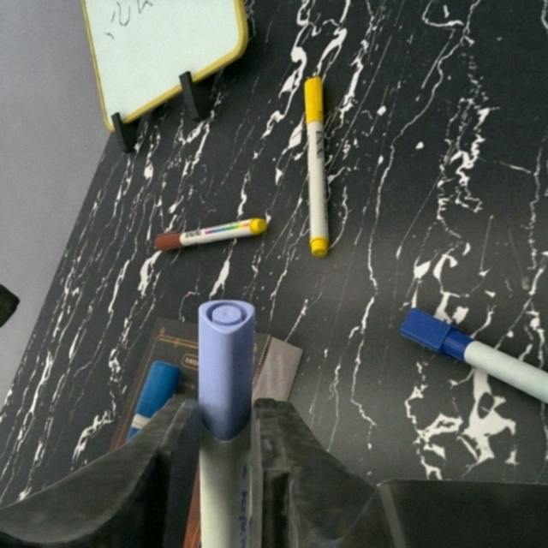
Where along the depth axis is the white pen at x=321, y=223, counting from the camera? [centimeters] Depth: 34.8 centimeters.
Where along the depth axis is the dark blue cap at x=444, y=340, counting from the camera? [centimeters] Depth: 24.8 centimeters.
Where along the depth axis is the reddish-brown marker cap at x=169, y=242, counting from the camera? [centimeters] Depth: 48.9 centimeters.
